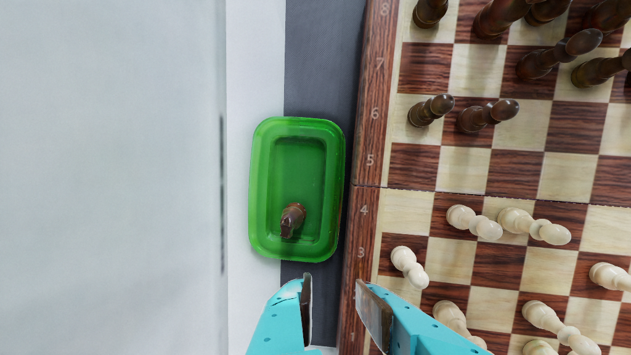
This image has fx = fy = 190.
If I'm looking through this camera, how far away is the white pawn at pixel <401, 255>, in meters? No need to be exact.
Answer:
0.12 m
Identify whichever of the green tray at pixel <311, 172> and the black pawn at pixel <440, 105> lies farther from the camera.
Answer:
the green tray
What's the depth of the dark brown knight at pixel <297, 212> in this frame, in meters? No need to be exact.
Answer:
0.13 m
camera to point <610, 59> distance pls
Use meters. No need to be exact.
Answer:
0.10 m
